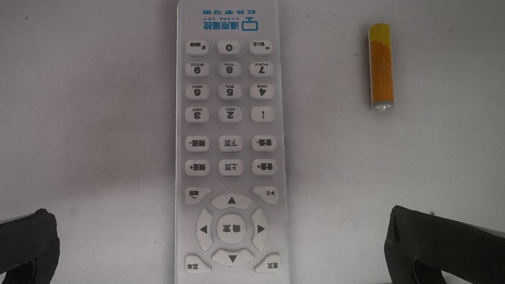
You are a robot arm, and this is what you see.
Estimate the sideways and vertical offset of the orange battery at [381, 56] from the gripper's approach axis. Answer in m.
right by 0.080 / up by 0.037

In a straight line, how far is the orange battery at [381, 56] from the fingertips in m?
0.136

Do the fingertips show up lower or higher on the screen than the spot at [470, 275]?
Higher

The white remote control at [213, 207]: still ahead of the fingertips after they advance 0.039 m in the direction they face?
Yes

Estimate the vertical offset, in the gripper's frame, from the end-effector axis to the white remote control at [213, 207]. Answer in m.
down by 0.020

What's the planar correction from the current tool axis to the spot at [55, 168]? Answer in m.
left by 0.078 / down by 0.013

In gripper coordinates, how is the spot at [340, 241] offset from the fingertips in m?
right by 0.057 / down by 0.042 / forward by 0.062

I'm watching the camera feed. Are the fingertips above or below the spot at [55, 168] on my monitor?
Below

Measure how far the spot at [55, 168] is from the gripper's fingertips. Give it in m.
0.113

